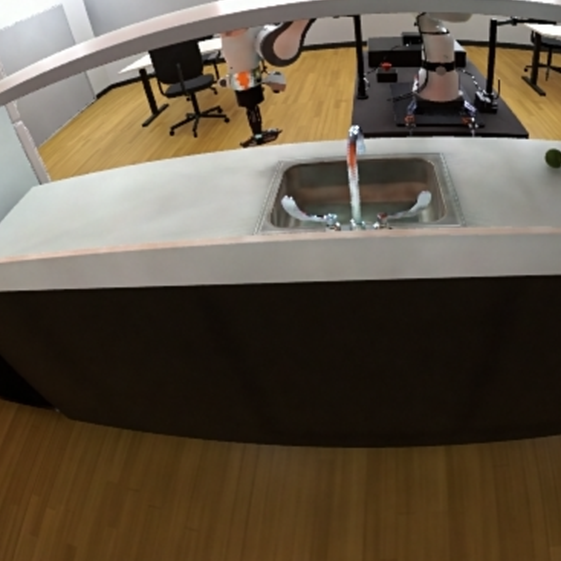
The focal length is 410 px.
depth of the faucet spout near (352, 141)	68.3 centimetres
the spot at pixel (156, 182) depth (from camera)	123.3 centimetres
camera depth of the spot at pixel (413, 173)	108.0 centimetres
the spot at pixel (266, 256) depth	75.6 centimetres
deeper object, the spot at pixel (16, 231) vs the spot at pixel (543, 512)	the spot at pixel (16, 231)
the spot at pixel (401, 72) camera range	165.0 centimetres
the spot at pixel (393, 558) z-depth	104.4 centimetres
